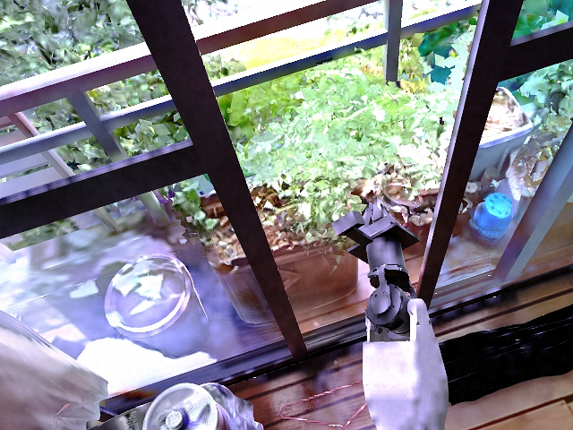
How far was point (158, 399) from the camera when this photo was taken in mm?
1128

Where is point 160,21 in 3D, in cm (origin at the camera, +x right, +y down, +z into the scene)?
(-13.6, -21.0, 49.9)

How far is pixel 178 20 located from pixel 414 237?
0.484m

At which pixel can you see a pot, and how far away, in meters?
[222,419], 1.153 meters

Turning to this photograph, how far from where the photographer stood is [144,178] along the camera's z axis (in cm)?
68.5

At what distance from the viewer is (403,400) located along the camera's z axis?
62.4 cm

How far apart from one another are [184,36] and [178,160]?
0.661 feet

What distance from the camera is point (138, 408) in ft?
4.297

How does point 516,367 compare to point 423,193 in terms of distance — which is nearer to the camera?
point 516,367

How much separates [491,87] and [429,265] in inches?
24.15

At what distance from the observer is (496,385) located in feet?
4.766

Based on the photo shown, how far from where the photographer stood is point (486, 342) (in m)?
1.523

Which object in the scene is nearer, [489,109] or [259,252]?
[489,109]

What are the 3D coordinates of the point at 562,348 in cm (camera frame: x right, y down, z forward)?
(88.5, 42.6, 147.9)

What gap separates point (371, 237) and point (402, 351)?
183mm

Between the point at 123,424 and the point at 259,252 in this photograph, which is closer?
the point at 259,252

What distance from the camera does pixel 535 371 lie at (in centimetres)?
145.7

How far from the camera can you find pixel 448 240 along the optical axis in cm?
114.5
